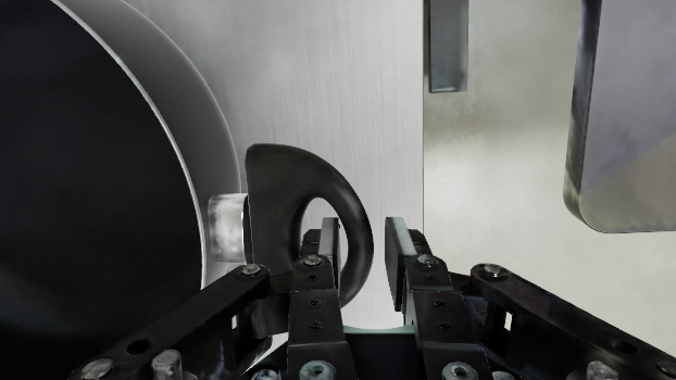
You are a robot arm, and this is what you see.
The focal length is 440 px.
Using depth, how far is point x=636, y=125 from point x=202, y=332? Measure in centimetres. Straight line: 23.4 centimetres.
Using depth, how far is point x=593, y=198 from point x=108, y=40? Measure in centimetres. Straight line: 24.7 centimetres.
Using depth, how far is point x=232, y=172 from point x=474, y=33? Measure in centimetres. Straight line: 104.0 centimetres.
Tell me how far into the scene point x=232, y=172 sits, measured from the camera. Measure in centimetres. Looks like 23.4 centimetres.
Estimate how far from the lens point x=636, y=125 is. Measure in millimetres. About 227 millimetres from the camera.
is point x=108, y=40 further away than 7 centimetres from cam Yes.
